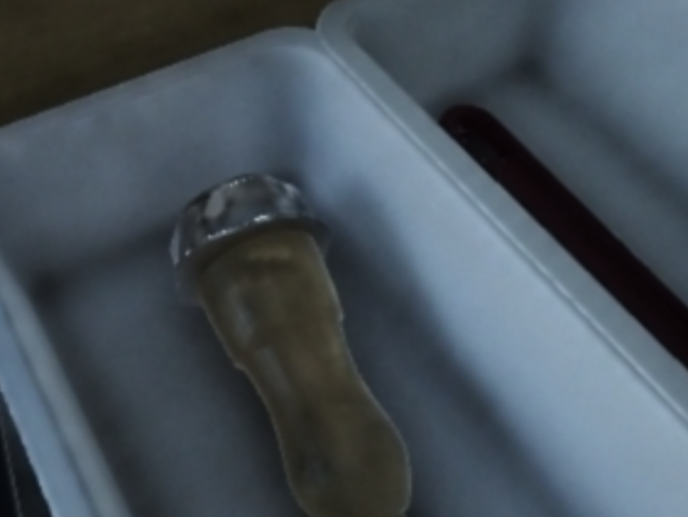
**Report the depth value at the ice pick seen at (351, 479). I need it in cm. Digits only.**
12.2

**From where this photo was taken, how far away is the spot at pixel (608, 221) in cm? Digits only.**
20.0

**Please report the distance between the lens and the spot at pixel (116, 60). I need it in cm. Digits only.**
15.3

